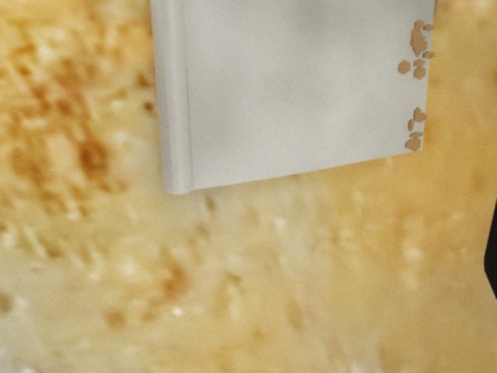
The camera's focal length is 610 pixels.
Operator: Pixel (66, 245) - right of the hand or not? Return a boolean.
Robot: false
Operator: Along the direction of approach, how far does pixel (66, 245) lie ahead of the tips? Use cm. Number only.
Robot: 8.6
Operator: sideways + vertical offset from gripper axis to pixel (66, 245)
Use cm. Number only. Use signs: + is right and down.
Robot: -3.4, 4.9
